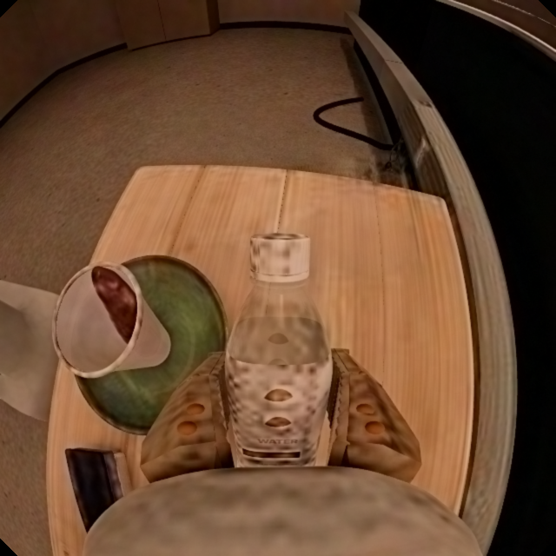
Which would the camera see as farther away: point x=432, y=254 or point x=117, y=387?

point x=432, y=254

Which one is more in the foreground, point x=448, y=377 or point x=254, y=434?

point x=254, y=434

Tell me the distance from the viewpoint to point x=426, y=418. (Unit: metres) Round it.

0.26

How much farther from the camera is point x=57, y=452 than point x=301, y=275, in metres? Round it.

0.10

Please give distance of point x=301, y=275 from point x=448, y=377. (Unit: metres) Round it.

0.30

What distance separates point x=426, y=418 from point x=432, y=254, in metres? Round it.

0.24

